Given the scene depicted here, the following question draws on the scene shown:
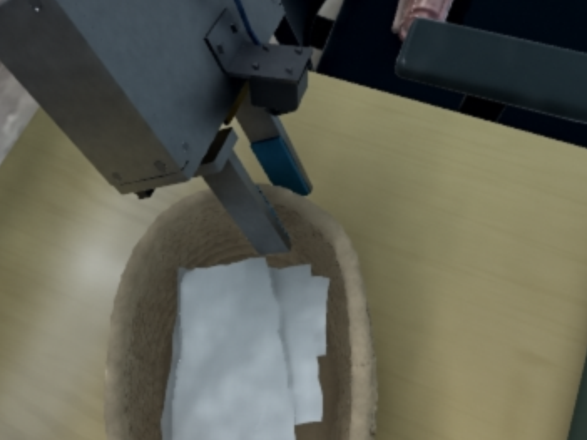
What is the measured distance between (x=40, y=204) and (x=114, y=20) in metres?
0.268

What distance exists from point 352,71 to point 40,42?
2.286ft

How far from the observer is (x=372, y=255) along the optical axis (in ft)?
1.194

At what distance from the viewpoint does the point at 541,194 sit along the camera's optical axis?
385mm

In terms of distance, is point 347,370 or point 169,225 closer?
point 169,225

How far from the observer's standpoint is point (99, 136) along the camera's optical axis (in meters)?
0.193

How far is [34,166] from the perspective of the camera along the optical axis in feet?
1.332

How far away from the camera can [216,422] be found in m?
0.257

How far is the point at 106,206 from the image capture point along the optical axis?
0.387m

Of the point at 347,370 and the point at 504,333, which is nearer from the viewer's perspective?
the point at 347,370

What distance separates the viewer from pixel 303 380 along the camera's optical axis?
0.848 feet

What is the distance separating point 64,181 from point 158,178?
0.793 feet

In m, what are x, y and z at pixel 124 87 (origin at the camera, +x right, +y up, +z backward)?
(-0.061, 0.046, -0.173)

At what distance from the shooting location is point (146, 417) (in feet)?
0.935

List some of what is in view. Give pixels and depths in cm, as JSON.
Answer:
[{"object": "white tissues", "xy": [253, 330], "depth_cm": 27.4}, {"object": "reddish-pink container", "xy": [413, 4], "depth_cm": 79.5}]

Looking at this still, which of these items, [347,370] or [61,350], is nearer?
[347,370]

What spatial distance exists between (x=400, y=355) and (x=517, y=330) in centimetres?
8.4

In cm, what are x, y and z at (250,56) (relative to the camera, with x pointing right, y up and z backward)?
(-2.1, 7.5, -23.5)
